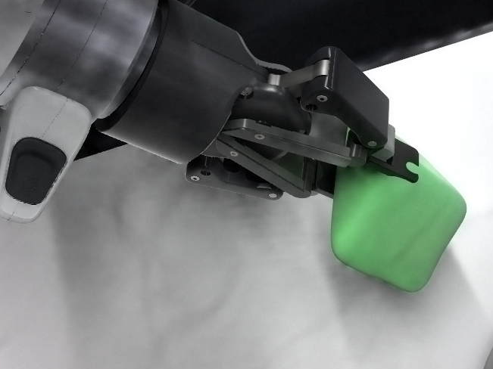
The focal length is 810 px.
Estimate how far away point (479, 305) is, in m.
0.545
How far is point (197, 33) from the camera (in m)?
0.387
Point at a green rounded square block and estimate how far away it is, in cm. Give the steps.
Pixel: (407, 219)
Edges: (334, 184), (449, 242)
Span in pixels = √((449 − 334)² + (242 − 184)²) = 129 px
Actual span ≈ 8.0 cm
Distance from the camera = focal length × actual span / span in pixels = 810 × 8.0 / 129 = 50.2 cm
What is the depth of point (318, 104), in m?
0.394
